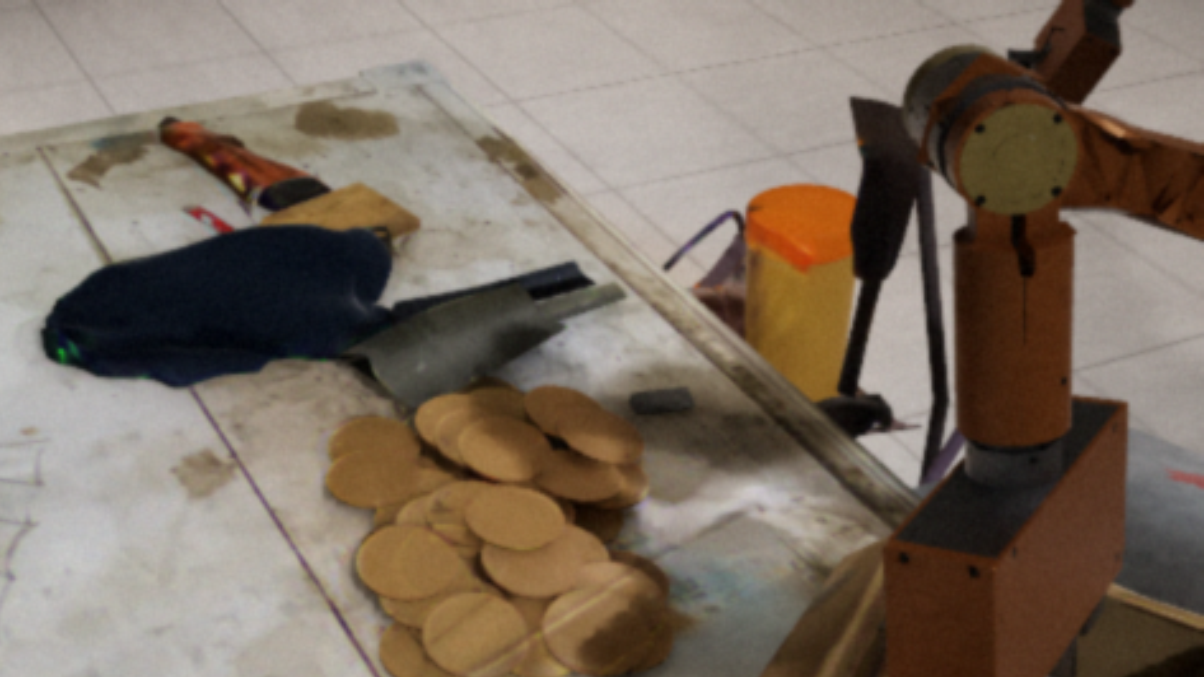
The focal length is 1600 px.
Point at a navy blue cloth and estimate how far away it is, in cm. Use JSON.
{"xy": [304, 301], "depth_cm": 106.1}
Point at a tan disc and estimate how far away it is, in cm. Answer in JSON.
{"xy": [378, 469], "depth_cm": 95.7}
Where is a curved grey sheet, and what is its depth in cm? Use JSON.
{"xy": [446, 349], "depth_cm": 104.2}
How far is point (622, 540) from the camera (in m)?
0.926
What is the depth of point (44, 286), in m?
1.113
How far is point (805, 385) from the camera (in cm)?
164.8
